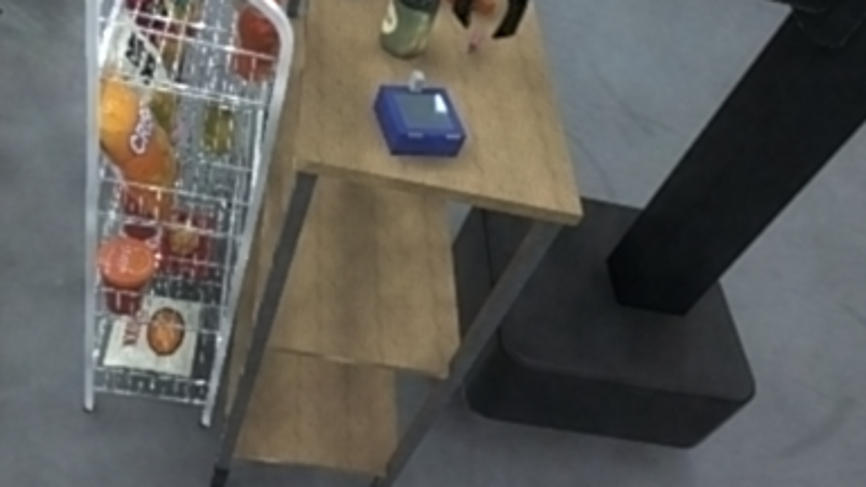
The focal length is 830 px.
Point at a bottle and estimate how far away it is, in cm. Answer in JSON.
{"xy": [402, 16], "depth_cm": 113.9}
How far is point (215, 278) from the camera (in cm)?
205.8
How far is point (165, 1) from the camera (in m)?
1.469
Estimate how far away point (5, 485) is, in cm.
161.4
